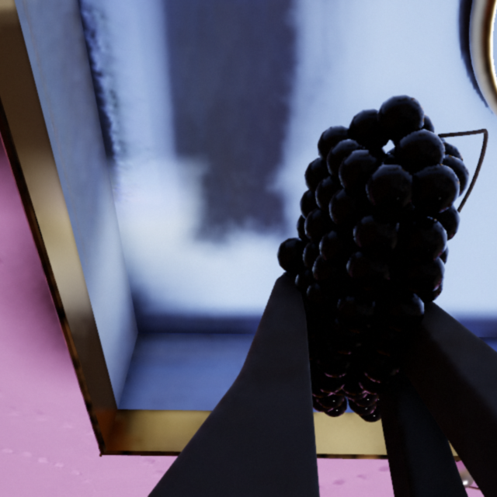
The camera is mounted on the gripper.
From fingertips to the gold bangle at pixel (479, 24), what's the distance?
A. 4.0 centimetres B. 5.8 centimetres C. 2.7 centimetres D. 8.5 centimetres

B

